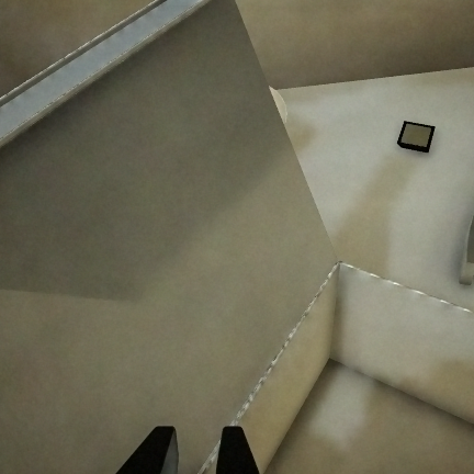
Distance from the claw tips to the spot at <337, 75> is estimated at 441 millimeters.
Lining my fingers up with the small flat square takes a sideways move of 119 millimeters right.
Compared with the jaws, the spot at <311, 188> is off to the right.
